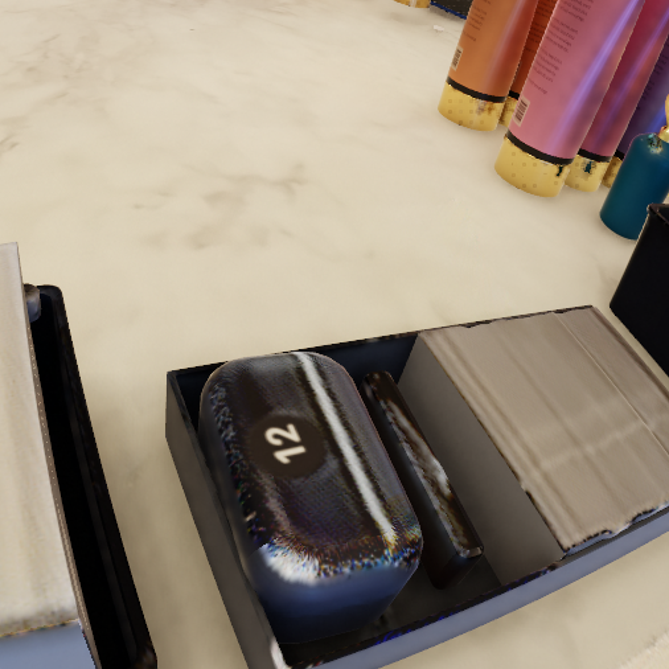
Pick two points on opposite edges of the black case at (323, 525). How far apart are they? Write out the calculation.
Actual size ~ 7.5 cm
Edge pixels: (264, 355), (359, 627)
Size in pixels = sqrt((359 - 264)**2 + (627 - 355)**2) = 288 px
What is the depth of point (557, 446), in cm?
17.9
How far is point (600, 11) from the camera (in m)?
0.280
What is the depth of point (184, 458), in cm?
17.6
